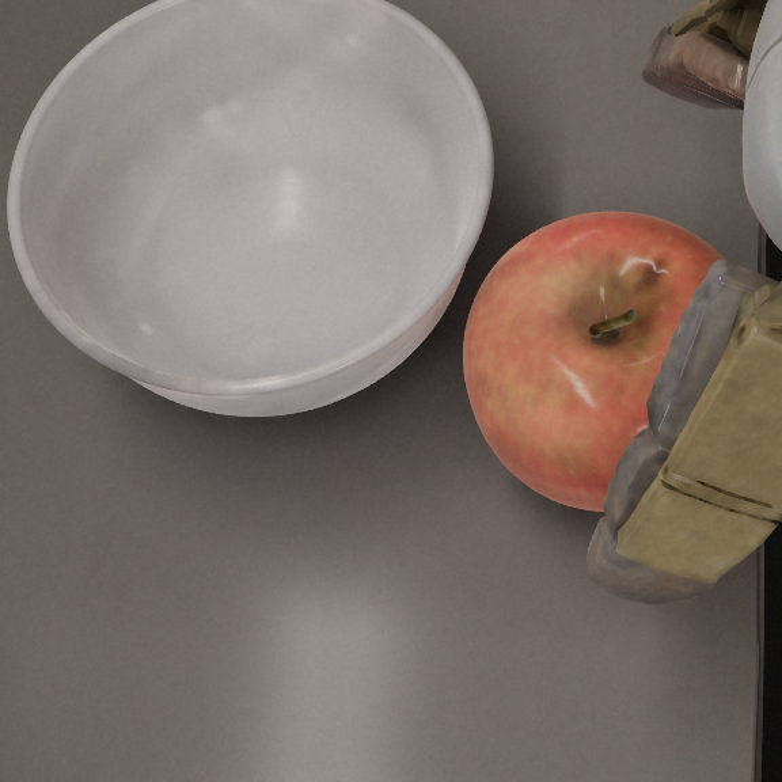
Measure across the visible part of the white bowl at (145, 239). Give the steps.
Real size: about 12.8 cm
Opposite edges: (7, 208), (488, 208)
Size in the image = 488 - 7 = 481 px
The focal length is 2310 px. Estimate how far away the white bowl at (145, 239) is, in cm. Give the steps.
Distance = focal length * real size / size in the image = 2310 * 12.8 / 481 = 61.5 cm
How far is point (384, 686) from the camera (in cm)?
61.7
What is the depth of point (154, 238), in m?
0.663
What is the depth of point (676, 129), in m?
0.689
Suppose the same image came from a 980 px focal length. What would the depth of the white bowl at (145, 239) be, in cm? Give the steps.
Distance = focal length * real size / size in the image = 980 * 12.8 / 481 = 26.1 cm
